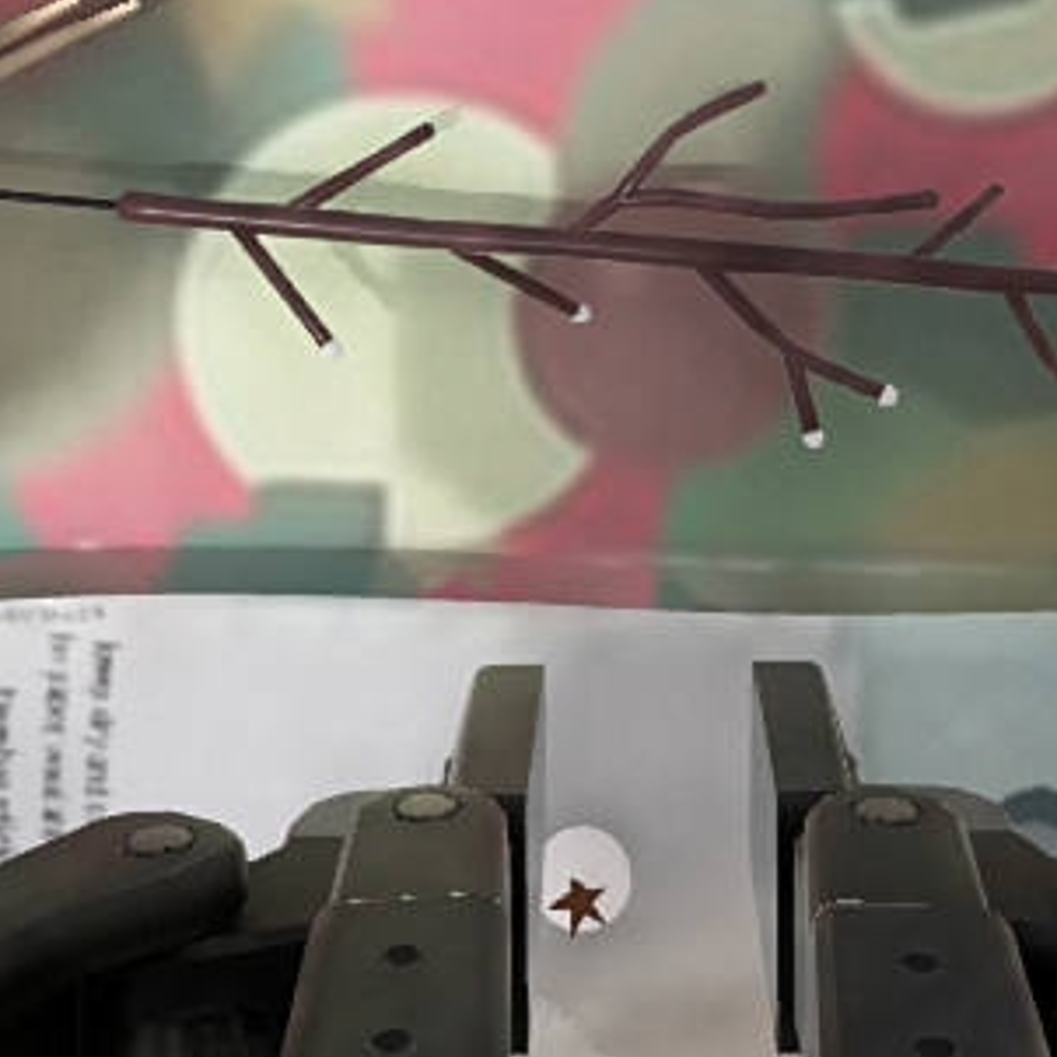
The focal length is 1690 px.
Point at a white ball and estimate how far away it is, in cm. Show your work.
Position in the image: (579, 862)
Opposite edges: (586, 826), (586, 930)
Size in pixels = 930 − 826 = 104 px
Real size ≈ 1.2 cm
Distance from the camera = focal length × real size / size in pixels = 1690 × 1.2 / 104 = 19.5 cm
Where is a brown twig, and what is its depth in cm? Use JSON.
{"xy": [134, 208], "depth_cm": 20.0}
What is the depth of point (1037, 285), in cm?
20.7
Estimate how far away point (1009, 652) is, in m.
0.21
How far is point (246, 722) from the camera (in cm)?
21.1
